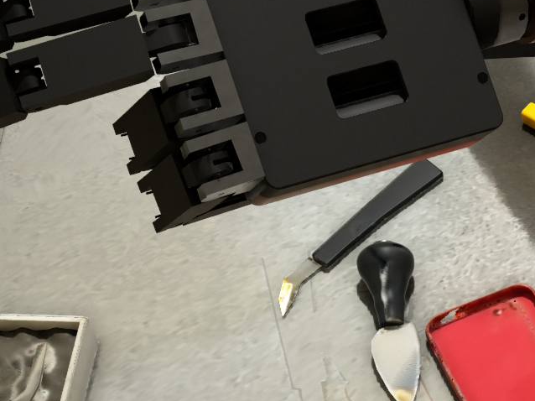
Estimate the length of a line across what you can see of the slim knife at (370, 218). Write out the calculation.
True size ≈ 13.6 cm
Endpoints: (278, 300), (433, 164)
Size in the image = √((433 - 278)² + (300 - 164)²) = 206 px
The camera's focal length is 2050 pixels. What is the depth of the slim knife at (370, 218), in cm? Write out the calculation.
Distance from the camera = focal length · true size / size in the image = 2050 · 13.6 / 206 = 135.3 cm
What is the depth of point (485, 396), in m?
1.222
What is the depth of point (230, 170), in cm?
88.2
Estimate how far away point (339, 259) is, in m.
1.293
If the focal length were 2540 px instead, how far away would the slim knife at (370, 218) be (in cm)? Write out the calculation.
Distance from the camera = focal length · true size / size in the image = 2540 · 13.6 / 206 = 167.7 cm
